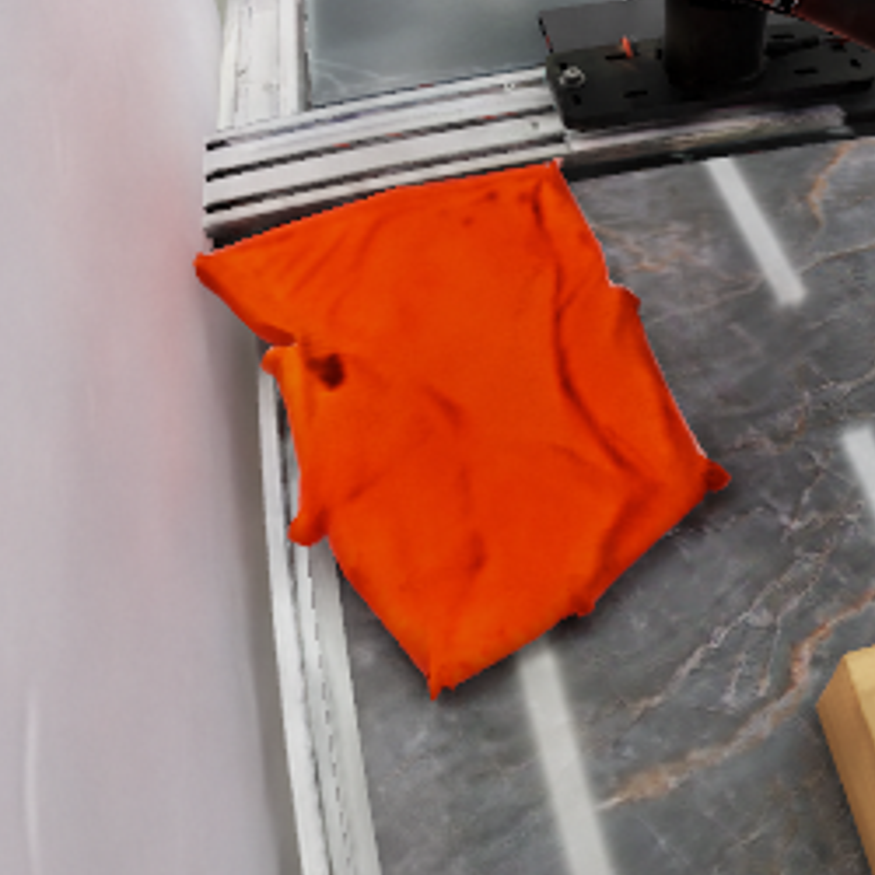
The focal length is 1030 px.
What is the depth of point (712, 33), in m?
0.553
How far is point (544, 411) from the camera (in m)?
0.450
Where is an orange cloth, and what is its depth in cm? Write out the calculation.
Location: (411, 411)
Endpoints: (297, 485), (640, 311)
Size in the image = √((640 - 297)² + (485 - 311)²) = 385 px
Physical size ≈ 17.8 cm
Depth = focal length · physical size / size in the image = 1030 · 17.8 / 385 = 47.6 cm
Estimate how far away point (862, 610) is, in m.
0.410
